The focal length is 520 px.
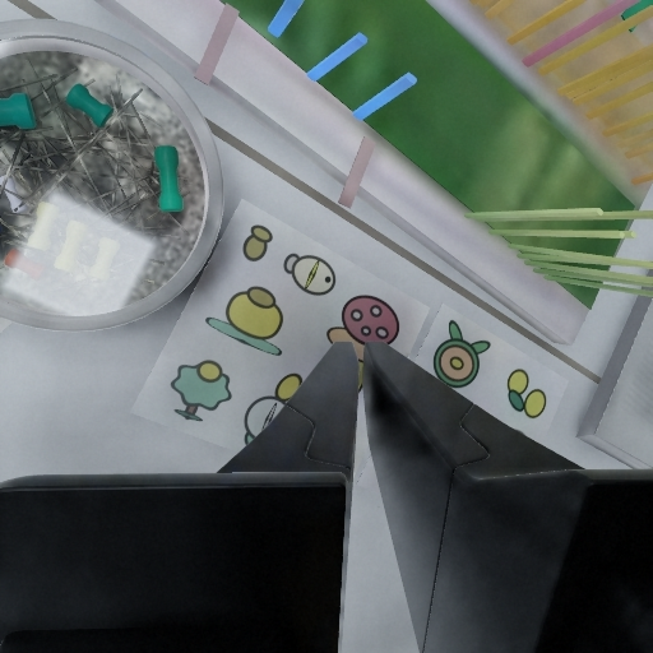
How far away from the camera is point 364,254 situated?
0.167m

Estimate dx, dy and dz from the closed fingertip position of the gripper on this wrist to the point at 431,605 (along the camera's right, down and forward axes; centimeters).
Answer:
(0.8, 3.0, -4.1)

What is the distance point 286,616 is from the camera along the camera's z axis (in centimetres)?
4.2

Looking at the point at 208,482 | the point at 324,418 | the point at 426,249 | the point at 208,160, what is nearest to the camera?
the point at 208,482

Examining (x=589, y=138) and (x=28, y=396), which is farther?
(x=589, y=138)

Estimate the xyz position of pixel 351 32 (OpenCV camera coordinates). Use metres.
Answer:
(0.007, -0.084, 0.147)

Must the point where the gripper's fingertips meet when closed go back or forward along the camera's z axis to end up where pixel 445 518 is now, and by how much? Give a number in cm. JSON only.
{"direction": "back", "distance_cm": 4.8}

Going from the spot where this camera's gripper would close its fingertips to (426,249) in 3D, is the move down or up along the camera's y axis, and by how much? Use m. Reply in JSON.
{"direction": "up", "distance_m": 0.034}

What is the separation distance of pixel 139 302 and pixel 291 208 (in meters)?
0.062

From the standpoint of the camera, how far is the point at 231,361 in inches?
5.96

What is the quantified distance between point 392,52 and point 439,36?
18 millimetres

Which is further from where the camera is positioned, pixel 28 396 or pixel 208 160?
pixel 28 396

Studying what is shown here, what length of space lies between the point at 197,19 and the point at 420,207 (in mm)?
81

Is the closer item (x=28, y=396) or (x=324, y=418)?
(x=324, y=418)

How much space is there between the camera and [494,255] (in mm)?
174

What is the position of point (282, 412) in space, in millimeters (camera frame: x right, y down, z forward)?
(-6, 12, 74)

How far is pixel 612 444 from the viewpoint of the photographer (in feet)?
0.666

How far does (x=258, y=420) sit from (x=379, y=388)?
73 millimetres

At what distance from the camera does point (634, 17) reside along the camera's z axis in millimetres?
142

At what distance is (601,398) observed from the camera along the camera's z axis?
0.674ft

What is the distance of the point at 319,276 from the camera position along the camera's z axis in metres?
0.159

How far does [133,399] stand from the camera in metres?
0.145

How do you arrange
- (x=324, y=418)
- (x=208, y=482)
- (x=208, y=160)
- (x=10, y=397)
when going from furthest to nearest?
(x=10, y=397) → (x=208, y=160) → (x=324, y=418) → (x=208, y=482)

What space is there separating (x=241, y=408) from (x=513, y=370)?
0.102 meters

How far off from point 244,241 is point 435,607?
10.8 centimetres

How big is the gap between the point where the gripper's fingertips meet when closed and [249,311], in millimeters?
51

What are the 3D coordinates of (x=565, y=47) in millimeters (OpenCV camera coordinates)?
(82, -95, 177)
